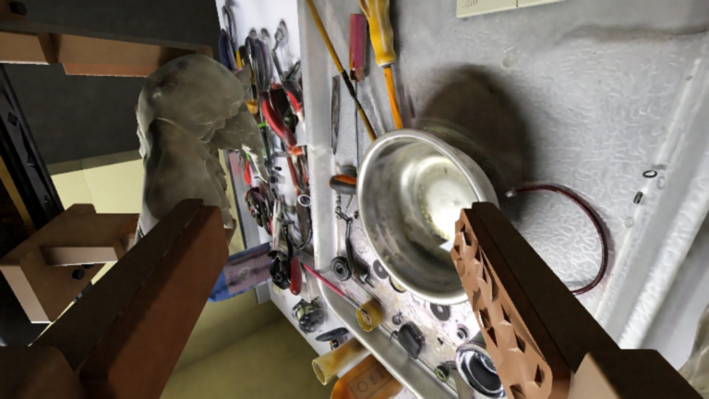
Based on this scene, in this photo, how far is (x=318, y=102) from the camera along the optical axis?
0.39 m

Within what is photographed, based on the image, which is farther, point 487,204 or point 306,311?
point 306,311

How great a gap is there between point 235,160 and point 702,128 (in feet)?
2.10

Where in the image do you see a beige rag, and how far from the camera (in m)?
(202,90), 0.088 m

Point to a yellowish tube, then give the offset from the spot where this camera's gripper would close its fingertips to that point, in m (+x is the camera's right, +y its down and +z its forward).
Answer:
(326, 373), offset (-0.032, 0.214, 0.366)

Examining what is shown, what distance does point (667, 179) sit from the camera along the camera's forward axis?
0.17 m

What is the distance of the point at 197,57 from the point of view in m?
0.09

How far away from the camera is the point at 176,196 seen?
0.07m

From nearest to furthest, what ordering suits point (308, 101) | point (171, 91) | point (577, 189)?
1. point (171, 91)
2. point (577, 189)
3. point (308, 101)

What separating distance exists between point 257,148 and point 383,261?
0.20 meters

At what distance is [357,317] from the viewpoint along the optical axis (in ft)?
1.44

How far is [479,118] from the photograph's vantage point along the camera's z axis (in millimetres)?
251

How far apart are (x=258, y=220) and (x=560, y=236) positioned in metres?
0.49

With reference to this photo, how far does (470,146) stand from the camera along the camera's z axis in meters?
0.26

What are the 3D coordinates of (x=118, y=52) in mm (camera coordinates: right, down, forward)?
(-62, -38, 90)

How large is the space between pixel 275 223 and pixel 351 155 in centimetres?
24.3

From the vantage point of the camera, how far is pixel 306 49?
36.0 cm

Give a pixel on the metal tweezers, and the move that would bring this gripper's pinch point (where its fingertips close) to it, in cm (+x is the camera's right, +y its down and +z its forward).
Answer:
[336, 102], offset (-1.7, -11.3, 30.7)

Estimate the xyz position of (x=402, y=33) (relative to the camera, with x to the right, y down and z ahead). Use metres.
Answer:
(0.039, -0.138, 0.285)

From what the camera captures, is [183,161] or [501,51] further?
[501,51]
